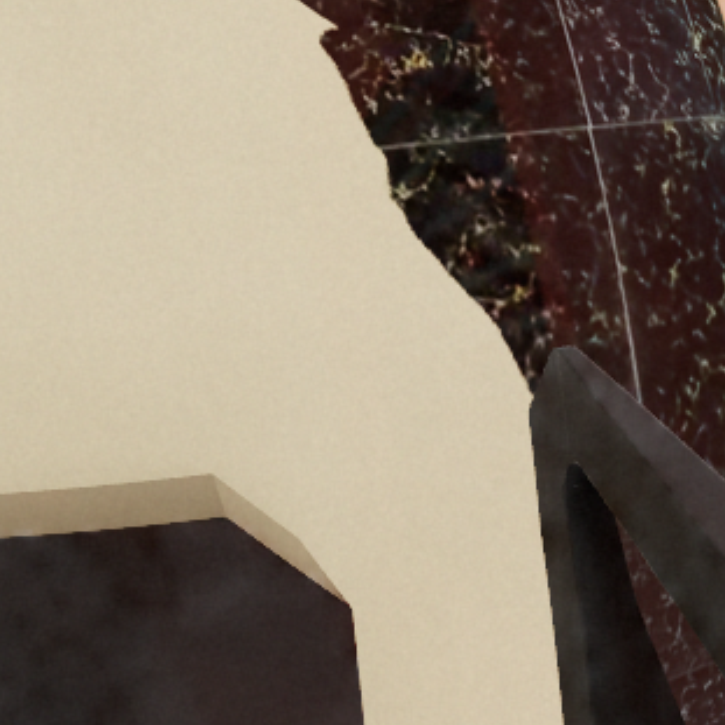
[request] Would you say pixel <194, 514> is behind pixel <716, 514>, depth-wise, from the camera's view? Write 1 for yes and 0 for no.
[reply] 1
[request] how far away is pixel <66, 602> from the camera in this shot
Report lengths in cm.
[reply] 40.2
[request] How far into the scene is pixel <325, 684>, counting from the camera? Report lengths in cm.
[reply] 43.2
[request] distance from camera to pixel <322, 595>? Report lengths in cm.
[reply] 43.2
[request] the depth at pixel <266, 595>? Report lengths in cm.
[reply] 42.6
